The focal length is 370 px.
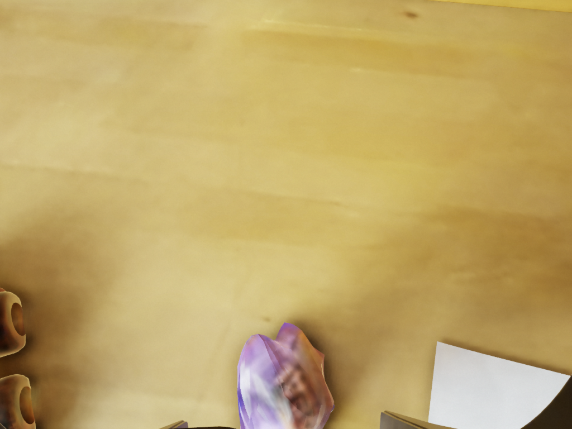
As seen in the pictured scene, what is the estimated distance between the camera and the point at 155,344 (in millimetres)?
192

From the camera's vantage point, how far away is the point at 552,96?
0.788 feet

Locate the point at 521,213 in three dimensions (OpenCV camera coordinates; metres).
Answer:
(0.135, 0.000, 0.215)

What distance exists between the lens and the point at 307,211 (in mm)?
215

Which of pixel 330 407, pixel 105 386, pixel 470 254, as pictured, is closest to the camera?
pixel 330 407

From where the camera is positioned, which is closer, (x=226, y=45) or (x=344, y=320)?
(x=344, y=320)

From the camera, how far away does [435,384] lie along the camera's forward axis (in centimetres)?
18.3

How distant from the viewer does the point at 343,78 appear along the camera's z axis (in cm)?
24.4

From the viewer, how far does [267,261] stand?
0.676 feet

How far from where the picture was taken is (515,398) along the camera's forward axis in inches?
7.18

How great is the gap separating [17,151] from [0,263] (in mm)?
69

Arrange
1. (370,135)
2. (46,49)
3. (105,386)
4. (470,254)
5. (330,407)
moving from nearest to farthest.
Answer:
(330,407) → (105,386) → (470,254) → (370,135) → (46,49)

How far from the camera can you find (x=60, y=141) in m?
0.230

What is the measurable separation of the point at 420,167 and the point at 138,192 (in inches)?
6.61

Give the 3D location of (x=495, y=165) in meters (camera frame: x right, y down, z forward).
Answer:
(0.126, -0.030, 0.225)

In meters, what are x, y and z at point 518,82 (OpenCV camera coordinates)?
(0.152, -0.086, 0.244)

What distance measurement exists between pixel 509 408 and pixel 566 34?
0.245 metres

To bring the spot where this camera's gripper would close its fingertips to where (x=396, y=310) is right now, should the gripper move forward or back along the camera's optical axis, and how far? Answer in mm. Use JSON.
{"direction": "forward", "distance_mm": 53}

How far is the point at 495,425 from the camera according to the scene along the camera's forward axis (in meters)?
0.179

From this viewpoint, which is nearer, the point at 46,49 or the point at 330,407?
the point at 330,407

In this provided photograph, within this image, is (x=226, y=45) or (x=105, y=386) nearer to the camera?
(x=105, y=386)

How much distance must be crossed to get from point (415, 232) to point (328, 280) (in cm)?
5.7

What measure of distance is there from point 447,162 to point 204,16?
191 millimetres

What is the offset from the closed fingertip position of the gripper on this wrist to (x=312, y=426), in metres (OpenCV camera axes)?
(0.011, 0.005, 0.009)

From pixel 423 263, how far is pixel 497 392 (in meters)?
0.070

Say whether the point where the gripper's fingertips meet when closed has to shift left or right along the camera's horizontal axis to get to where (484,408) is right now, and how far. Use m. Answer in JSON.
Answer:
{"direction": "right", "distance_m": 0.096}

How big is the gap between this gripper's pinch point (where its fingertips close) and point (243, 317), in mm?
63
